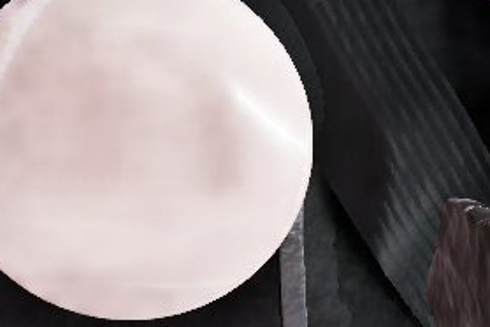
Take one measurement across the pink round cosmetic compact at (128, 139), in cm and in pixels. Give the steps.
Physical span: about 5.6 cm
Endpoints: (0, 268), (254, 14)
Span in the image = sqrt((254 - 0)^2 + (268 - 14)^2) = 359 px
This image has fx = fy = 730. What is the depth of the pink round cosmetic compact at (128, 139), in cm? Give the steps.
Distance = focal length * physical span / span in the image = 730 * 5.6 / 359 = 11.4 cm
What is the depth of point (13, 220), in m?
0.117
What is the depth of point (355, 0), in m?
0.122
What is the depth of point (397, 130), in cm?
12.2
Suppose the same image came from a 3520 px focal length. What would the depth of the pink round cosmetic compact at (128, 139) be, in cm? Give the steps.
Distance = focal length * physical span / span in the image = 3520 * 5.6 / 359 = 54.9 cm
